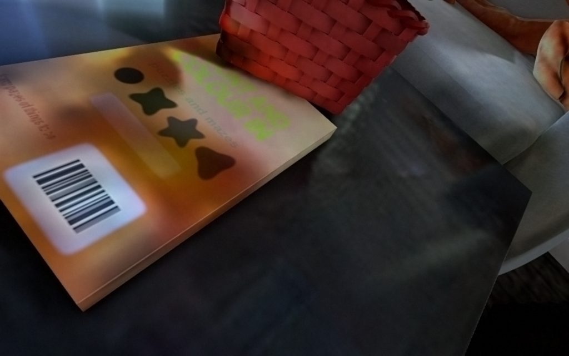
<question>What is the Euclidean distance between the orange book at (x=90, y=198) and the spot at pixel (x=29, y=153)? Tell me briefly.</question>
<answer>Somewhere around 35 mm.</answer>
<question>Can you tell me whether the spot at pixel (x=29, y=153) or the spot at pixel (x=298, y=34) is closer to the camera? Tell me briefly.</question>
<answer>The spot at pixel (x=29, y=153).</answer>
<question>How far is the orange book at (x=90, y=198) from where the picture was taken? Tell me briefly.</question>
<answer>The depth is 122 mm.</answer>
